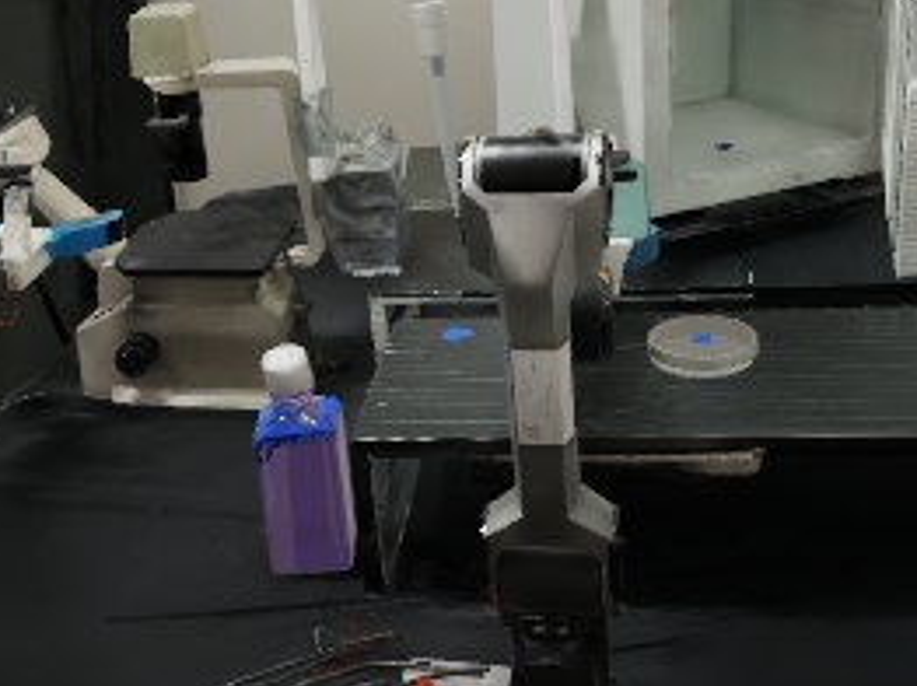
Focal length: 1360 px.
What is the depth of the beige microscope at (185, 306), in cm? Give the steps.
Real span ≈ 25.1 cm
Edge pixels: (98, 306), (311, 306)
Span in the image = 311 − 98 = 213 px
Depth = focal length × real span ÷ span in the image = 1360 × 25.1 ÷ 213 = 160.3 cm
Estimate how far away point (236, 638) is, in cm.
113.3
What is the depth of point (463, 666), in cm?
103.1
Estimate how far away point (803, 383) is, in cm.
113.0
